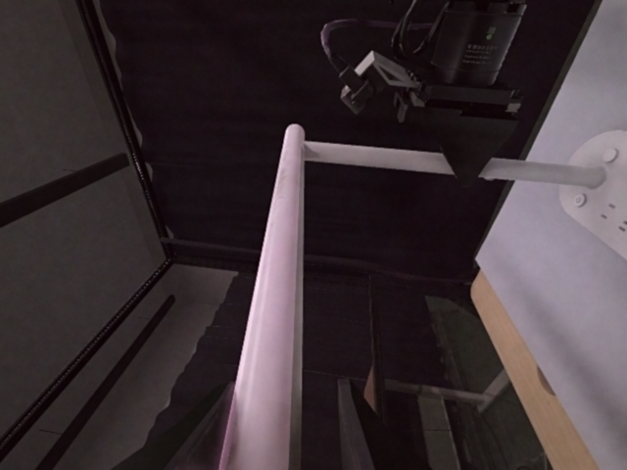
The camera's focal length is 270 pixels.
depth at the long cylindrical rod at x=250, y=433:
80 millimeters
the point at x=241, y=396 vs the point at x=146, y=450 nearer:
The point at x=146, y=450
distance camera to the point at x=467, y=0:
212 millimeters
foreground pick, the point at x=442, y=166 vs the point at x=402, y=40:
The point at x=402, y=40
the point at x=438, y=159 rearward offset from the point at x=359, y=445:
230 millimeters
